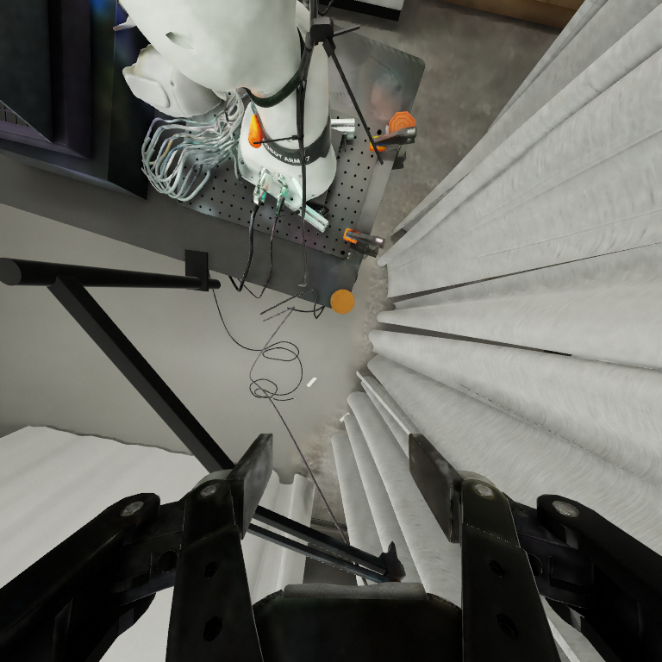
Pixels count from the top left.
Give the vertical distance between the gripper's pointing direction and the point at <326, 60> in the hand-mounted camera view. Answer: 15.9 inches up
Please report the distance between the fingertips and the point at <240, 13>. Answer: 11.7 inches
How far must the fingertips go to be at the point at <545, 384>? Answer: 17.6 inches
What's the approach distance from the fingertips to the point at <326, 60>? Answer: 4.7 inches
